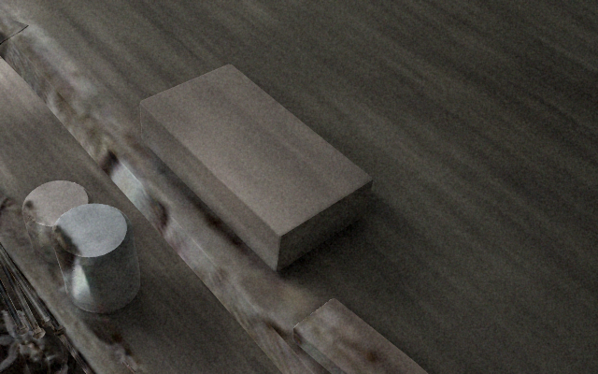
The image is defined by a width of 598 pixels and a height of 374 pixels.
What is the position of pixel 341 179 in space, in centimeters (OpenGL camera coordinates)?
(2.3, 0.4, -38.0)

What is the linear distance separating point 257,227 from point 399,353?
0.096 meters

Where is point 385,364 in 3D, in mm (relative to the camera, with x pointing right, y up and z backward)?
(41, -83, -327)

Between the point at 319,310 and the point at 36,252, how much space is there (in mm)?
573

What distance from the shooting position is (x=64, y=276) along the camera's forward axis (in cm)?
73.9

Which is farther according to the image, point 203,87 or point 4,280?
point 4,280

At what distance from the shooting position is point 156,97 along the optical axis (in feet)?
1.343

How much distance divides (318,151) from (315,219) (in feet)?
0.161

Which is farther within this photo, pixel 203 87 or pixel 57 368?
pixel 57 368

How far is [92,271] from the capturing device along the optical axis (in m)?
0.709

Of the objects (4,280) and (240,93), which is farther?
(4,280)

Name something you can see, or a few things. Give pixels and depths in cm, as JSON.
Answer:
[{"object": "small grey cylinder", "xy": [79, 248], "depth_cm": 70.6}, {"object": "wooden block", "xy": [186, 130], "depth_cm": 39.3}]

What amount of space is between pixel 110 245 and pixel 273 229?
40.7cm

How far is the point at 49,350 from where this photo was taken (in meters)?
0.913

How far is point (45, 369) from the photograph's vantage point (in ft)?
2.894

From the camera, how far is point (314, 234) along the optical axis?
372 mm

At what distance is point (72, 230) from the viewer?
72.0cm

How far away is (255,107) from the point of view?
0.413m
